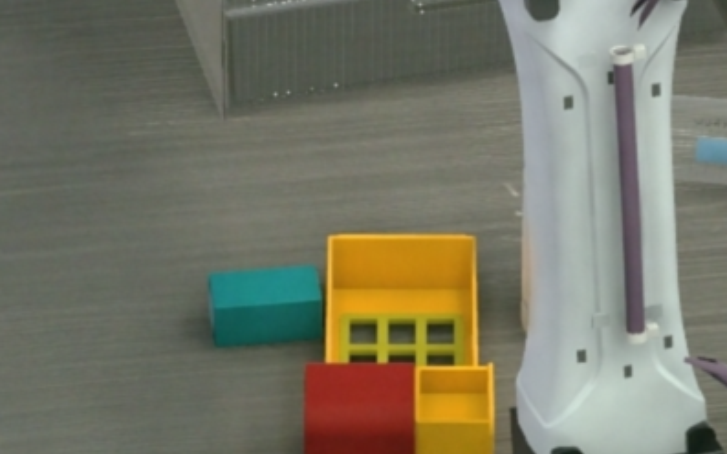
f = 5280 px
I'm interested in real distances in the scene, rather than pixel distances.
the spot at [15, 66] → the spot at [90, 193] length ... 0.10 m.
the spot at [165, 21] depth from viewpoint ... 2.46 m.
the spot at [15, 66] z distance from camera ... 2.43 m.
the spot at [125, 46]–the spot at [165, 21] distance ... 0.03 m.
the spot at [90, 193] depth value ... 2.35 m.
